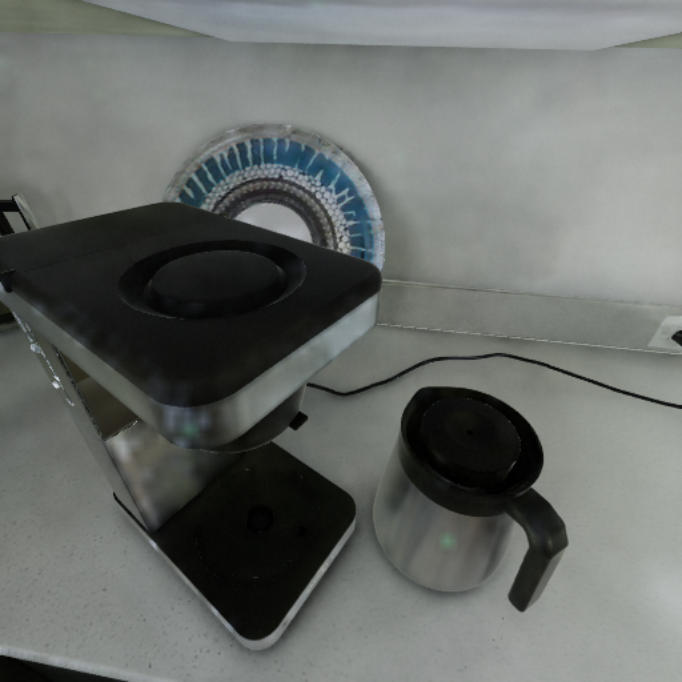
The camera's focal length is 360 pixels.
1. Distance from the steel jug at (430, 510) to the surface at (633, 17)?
Close to 452 mm.
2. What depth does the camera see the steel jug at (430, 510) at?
I'd estimate 335 mm.
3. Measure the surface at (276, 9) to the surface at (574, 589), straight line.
The distance is about 649 mm.
